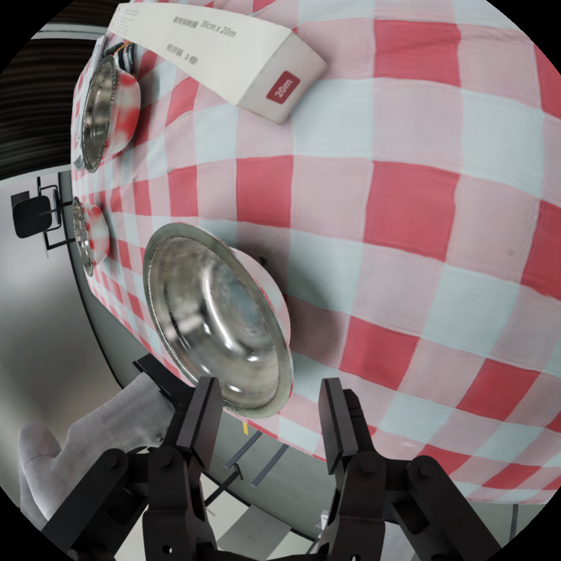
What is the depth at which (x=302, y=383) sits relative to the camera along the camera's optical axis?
0.16 metres

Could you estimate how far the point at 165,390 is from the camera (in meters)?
0.40

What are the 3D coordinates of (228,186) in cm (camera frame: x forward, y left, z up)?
(14.2, 3.3, 6.0)

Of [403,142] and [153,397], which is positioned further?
[153,397]

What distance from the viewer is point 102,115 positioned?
7.41 inches

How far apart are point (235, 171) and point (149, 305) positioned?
121 mm

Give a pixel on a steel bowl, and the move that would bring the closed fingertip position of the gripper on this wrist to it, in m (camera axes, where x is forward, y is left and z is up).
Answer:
(195, 289), offset (0.090, 0.064, 0.044)

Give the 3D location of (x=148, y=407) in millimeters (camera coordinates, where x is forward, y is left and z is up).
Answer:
(374, 259, -250)

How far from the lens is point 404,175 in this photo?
0.285ft

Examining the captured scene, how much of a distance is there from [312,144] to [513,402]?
18.4 centimetres

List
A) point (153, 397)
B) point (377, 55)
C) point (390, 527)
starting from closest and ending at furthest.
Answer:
1. point (377, 55)
2. point (390, 527)
3. point (153, 397)

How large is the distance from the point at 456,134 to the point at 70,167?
1.05 m

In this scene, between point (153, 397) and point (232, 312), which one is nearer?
point (232, 312)

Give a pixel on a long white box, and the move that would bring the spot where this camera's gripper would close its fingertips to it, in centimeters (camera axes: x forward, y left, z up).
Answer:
(236, 67), offset (-2.6, 1.3, 13.7)

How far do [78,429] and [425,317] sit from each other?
547 mm

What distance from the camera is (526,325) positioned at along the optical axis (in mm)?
69

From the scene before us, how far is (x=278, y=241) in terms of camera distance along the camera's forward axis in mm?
136

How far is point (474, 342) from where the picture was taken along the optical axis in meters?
0.09

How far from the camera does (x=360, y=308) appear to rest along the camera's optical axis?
120 millimetres
